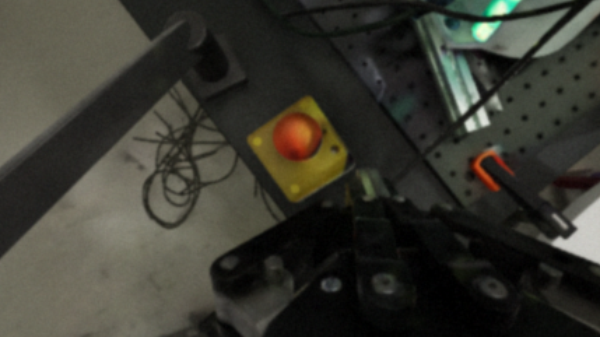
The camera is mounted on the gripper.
In its own frame, the gripper should go toward the stop button located at (284, 150) by 54 mm to the left and 2 mm up.
Horizontally, point (48, 137) is offset from the gripper to the left.
The range from the camera to the stop button located at (284, 150) is 222 mm.
